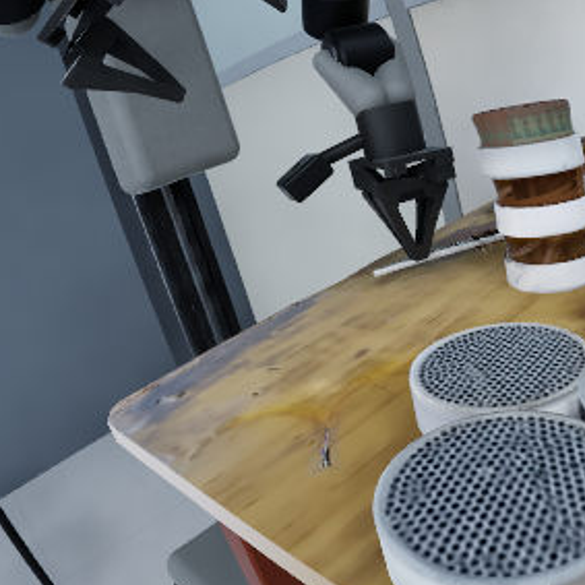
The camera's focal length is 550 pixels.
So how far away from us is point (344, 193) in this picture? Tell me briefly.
Somewhere near 1.823 meters.

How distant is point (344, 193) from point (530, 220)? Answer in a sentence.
My estimate is 1.452 meters.

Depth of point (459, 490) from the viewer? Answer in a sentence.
I'd estimate 0.158 meters.

